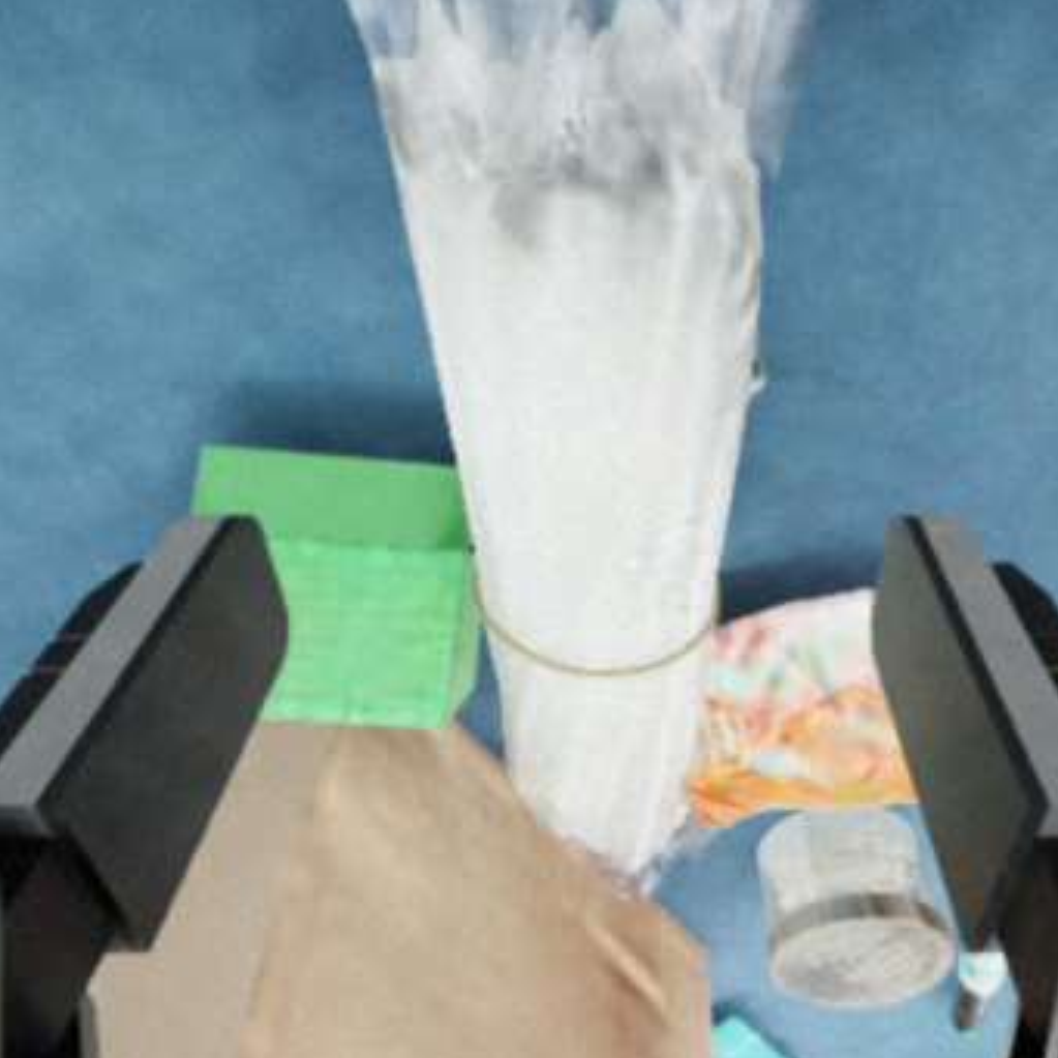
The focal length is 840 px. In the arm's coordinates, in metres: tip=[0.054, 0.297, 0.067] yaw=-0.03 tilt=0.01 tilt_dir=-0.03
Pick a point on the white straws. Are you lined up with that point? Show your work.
White straws: pixel (538, 231)
Spot straight below the gripper: (588, 425)
Gap right in the image ≈ -0.006 m
Gap up in the image ≈ 0.032 m
Image right, in the arm's axes = (cos(yaw), sin(yaw)) = (cos(-0.03), sin(-0.03)) = (1.000, -0.030)
Image up, in the arm's axes = (-sin(yaw), cos(yaw)) = (0.030, 1.000)
Move = gap right × image right + gap up × image up = -0.006 × (1.000, -0.030) + 0.032 × (0.030, 1.000) = (-0.005, 0.032) m
Goal = tip + move = (0.054, 0.297) + (-0.005, 0.032) = (0.049, 0.329) m
Length of the move = √((-0.005)² + 0.032²) = 0.032 m
Lined up (within 0.02 m)? 0.032 ≥ 0.02, so no
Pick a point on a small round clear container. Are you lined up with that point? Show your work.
Small round clear container: pixel (867, 839)
Spot straight below the gripper: (588, 425)
Gap right in the image ≈ 0.084 m
Gap up in the image ≈ -0.195 m
Image right, in the arm's axes = (cos(yaw), sin(yaw)) = (cos(-0.03), sin(-0.03)) = (1.000, -0.030)
Image up, in the arm's axes = (-sin(yaw), cos(yaw)) = (0.030, 1.000)
Move = gap right × image right + gap up × image up = 0.084 × (1.000, -0.030) + (-0.195) × (0.030, 1.000) = (0.078, -0.198) m
Goal = tip + move = (0.054, 0.297) + (0.078, -0.198) = (0.132, 0.099) m
Length of the move = √(0.078² + (-0.198)²) = 0.213 m
Lined up (within 0.02 m)? 0.213 ≥ 0.02, so no
